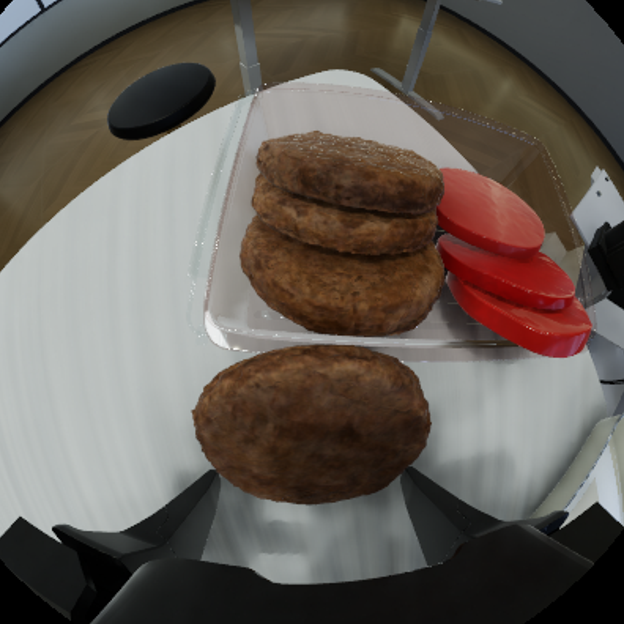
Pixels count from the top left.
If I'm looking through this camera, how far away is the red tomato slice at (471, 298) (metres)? Approx. 0.099 m
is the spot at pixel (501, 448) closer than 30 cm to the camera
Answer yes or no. Yes
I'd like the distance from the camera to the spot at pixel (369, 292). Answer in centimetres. Approx. 9.1 cm
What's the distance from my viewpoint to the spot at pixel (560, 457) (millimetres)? Approx. 129 mm
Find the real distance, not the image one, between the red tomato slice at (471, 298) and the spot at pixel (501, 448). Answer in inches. Approx. 4.3 in
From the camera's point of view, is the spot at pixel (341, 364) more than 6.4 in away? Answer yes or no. No
